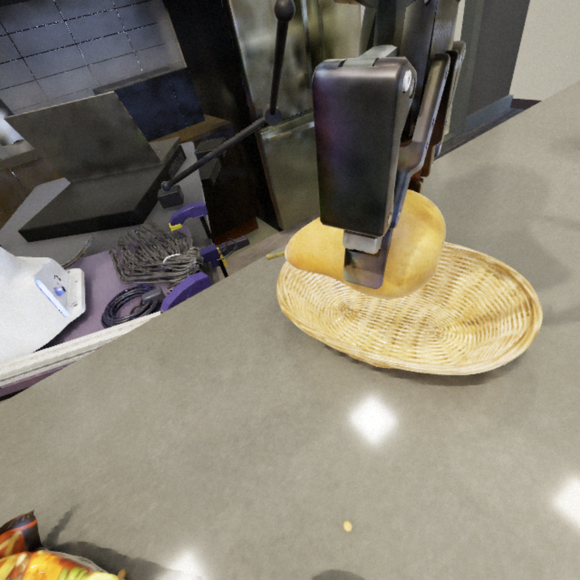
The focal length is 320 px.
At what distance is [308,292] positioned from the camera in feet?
1.162

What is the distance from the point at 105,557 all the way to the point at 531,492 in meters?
0.295

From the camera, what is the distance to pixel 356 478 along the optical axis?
23.5 cm

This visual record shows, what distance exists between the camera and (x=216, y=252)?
0.638 meters

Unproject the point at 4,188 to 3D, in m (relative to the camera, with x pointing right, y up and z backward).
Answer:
(-1.236, 0.438, -1.399)

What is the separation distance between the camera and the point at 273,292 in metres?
0.403

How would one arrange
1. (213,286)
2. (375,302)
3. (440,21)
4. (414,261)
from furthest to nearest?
(213,286)
(375,302)
(414,261)
(440,21)

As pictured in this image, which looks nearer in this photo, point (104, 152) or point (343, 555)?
point (343, 555)

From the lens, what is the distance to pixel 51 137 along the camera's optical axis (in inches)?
37.20

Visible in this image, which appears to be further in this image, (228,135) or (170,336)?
(228,135)

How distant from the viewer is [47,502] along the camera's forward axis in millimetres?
267

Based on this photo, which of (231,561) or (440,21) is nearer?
(440,21)

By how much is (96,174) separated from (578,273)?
1.248m

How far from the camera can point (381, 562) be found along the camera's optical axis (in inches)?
7.85

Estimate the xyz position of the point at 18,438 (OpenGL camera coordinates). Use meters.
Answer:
(-0.268, -0.146, -0.319)

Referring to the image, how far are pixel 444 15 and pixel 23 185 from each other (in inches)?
72.21

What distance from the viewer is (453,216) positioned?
446mm

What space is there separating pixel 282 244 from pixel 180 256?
152.9cm

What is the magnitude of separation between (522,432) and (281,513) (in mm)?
184

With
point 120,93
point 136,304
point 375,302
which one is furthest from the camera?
point 120,93

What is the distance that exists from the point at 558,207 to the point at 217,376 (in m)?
0.471

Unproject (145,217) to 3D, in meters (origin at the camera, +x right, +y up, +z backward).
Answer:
(-0.400, 0.199, -0.893)

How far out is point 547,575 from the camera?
0.182m
